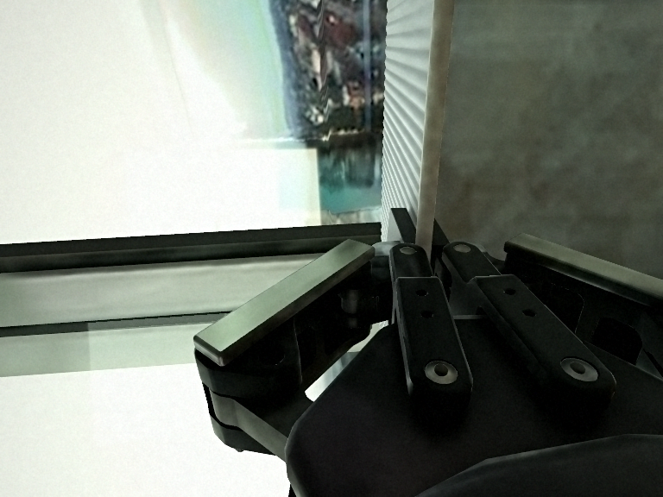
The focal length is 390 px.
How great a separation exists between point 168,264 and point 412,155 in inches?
29.46

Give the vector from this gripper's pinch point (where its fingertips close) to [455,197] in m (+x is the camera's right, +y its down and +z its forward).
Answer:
(0.059, -0.030, 0.119)

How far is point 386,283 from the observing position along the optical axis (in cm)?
12.0

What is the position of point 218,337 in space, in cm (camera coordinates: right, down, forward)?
(-2.4, 1.9, 8.4)

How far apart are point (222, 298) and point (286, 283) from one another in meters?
0.792

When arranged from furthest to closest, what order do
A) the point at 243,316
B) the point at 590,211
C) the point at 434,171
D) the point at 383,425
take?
1. the point at 590,211
2. the point at 434,171
3. the point at 243,316
4. the point at 383,425

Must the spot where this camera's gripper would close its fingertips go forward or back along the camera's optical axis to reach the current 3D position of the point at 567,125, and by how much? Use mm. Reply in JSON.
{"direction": "forward", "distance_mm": 96}

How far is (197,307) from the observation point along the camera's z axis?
861 mm

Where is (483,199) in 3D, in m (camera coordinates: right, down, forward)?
(0.113, -0.036, 0.290)

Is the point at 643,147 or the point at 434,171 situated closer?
the point at 434,171

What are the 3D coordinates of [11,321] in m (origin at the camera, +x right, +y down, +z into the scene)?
(-0.688, 0.157, 0.840)

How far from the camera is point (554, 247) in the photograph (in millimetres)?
116

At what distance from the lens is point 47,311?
83.5 centimetres

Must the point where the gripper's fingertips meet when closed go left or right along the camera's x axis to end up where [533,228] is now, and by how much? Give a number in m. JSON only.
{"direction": "right", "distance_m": 0.123}

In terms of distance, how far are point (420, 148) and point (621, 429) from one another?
0.329ft

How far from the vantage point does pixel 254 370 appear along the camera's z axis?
0.264 ft

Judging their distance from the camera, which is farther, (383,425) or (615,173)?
(615,173)

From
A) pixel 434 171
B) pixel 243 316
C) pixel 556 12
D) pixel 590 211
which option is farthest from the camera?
pixel 590 211

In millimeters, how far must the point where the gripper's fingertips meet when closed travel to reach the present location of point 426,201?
47

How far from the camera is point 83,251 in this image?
0.780 m

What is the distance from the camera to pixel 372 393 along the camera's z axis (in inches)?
3.04

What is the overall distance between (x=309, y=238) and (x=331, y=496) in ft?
2.450

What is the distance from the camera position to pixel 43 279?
0.799 meters

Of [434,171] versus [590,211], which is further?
[590,211]

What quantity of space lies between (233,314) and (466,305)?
63mm

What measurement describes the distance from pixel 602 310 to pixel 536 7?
21.2 centimetres

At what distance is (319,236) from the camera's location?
2.651 feet
